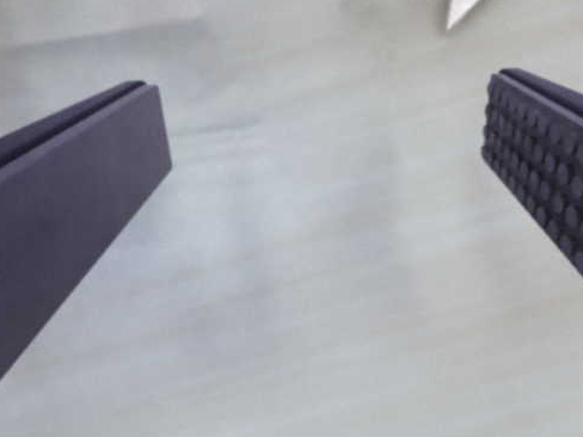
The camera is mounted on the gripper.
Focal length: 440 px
Distance of the surface at <50, 194> from camera < 0.04 meters?
no
What is the distance between the camera and the surface at <74, 198>?
0.067 meters
Length of the straight line joining the surface at <108, 180> and the surface at <74, 198>?
0.010 meters
Need depth of the surface at <108, 180> from the camera.
0.076 meters
How far away from the viewer does the surface at <80, 229> sit?
0.069 meters
